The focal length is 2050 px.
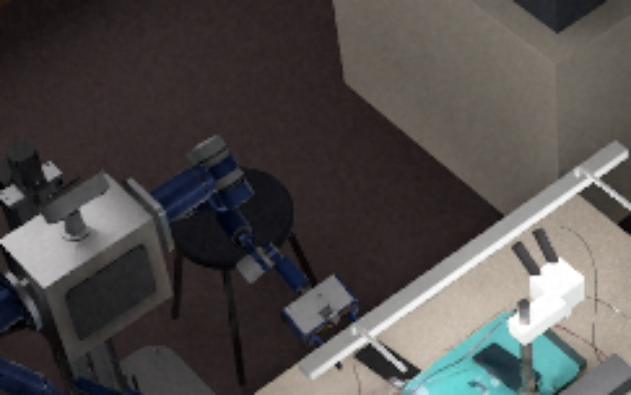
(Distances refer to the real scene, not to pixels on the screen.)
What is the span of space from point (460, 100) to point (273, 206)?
0.681 meters

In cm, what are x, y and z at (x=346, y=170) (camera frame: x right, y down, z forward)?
(9.4, -8.2, 614.8)

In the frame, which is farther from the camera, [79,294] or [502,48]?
[502,48]

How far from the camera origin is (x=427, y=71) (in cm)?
586.0

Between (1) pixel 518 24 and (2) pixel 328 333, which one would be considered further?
(2) pixel 328 333

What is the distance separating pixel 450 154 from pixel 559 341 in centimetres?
142.9

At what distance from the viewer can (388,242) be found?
5.942 meters

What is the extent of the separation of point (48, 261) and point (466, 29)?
164.4cm

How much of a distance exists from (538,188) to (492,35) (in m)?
0.508

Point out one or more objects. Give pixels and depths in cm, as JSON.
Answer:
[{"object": "microscope", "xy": [556, 294], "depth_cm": 439.3}]

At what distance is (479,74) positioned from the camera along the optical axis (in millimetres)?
5600

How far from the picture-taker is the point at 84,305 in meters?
4.391

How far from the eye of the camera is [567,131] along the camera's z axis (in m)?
5.436

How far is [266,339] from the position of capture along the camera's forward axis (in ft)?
18.898

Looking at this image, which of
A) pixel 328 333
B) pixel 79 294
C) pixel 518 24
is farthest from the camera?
pixel 328 333

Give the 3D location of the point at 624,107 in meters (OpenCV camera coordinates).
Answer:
(0.843, -0.245, 5.555)

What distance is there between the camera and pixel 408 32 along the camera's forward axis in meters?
5.819

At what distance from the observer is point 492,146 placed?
18.961 ft
